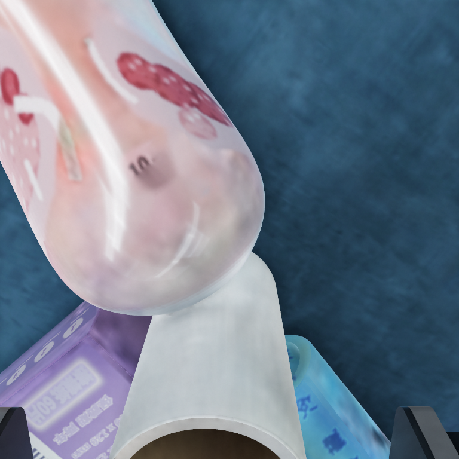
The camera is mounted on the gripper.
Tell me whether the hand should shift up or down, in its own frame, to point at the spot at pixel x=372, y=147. To aim directly at the spot at pixel x=372, y=147, the end effector must shift, in its own frame, up.
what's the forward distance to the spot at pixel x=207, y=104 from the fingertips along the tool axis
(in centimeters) The gripper's remaining advance to be level with the spot at pixel x=207, y=104 is 3.9 cm.
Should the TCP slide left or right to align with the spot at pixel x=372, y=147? Horizontally, the spot at pixel x=372, y=147 is offset from the gripper to the right.
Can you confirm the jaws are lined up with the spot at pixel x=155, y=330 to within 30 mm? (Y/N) Y
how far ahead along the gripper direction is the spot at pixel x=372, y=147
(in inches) To be level with the spot at pixel x=372, y=147, the gripper must still advance 3.1 in.
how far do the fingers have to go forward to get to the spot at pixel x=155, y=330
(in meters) The fingertips would draw even with the spot at pixel x=155, y=330 after a forward move of 0.027 m.
